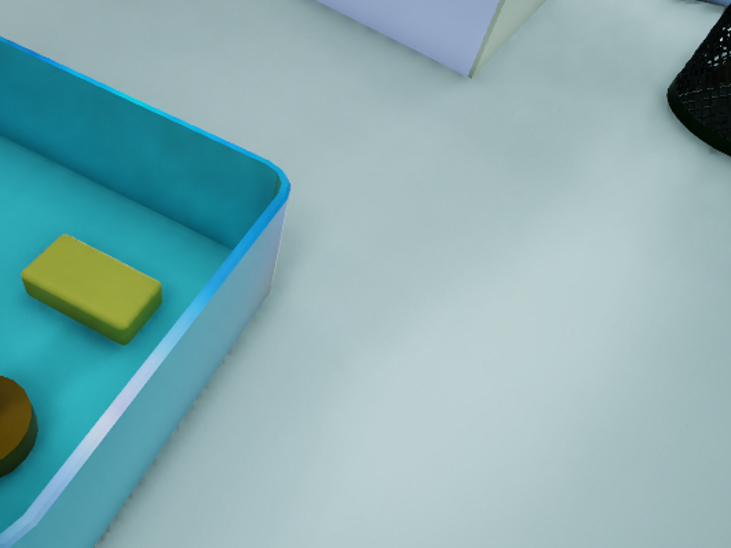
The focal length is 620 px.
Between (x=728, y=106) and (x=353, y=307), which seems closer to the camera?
(x=353, y=307)

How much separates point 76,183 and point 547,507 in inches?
7.88

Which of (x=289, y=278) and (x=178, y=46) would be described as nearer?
(x=289, y=278)

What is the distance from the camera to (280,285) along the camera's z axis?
0.225 m

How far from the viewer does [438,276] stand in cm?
24.6

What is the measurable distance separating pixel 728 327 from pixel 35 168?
0.928 feet

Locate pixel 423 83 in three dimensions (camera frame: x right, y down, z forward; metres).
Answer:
(0.029, -0.099, 0.326)

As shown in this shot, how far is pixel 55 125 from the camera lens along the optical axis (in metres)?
0.215

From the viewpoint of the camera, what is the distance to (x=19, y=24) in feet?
0.932

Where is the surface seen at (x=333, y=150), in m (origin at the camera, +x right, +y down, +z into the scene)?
(-0.015, -0.055, 0.278)

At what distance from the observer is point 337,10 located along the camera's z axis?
351 mm

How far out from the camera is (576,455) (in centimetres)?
21.1

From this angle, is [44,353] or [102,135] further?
[102,135]

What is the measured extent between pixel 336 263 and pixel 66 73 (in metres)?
0.114

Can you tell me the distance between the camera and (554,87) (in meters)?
0.351

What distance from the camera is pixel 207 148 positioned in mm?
193

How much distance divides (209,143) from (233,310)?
0.176ft

